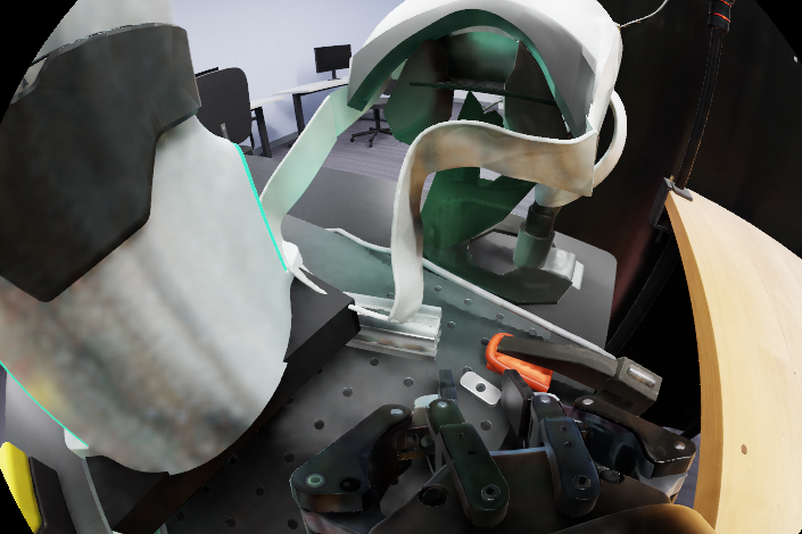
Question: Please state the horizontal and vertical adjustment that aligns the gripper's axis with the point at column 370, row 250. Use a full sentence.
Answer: Aligning the claw with the point at column 370, row 250 in the gripper frame takes 7.6 cm to the left and 7.3 cm up.

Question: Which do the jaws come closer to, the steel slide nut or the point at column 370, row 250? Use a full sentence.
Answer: Of the two candidates, the steel slide nut and the point at column 370, row 250, the one nearest the TCP is the steel slide nut.

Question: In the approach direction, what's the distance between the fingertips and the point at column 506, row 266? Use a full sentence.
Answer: Looking down the gripper's axis, the fingertips are behind the point at column 506, row 266 by 11.7 cm.

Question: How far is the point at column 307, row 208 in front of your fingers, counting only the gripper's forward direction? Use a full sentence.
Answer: Along the tool axis, the point at column 307, row 208 sits beyond the tool tip by 20.8 cm.

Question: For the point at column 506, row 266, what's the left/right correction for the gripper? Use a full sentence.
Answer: The side offset from the fingertips to the point at column 506, row 266 works out to 4.6 cm to the right.

